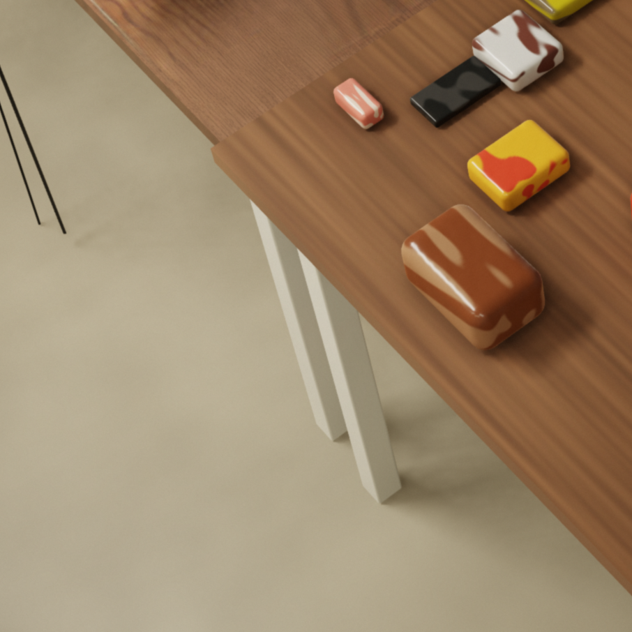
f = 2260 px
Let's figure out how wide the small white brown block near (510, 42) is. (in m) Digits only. 0.08
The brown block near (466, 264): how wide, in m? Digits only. 0.10
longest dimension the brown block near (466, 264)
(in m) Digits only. 0.14
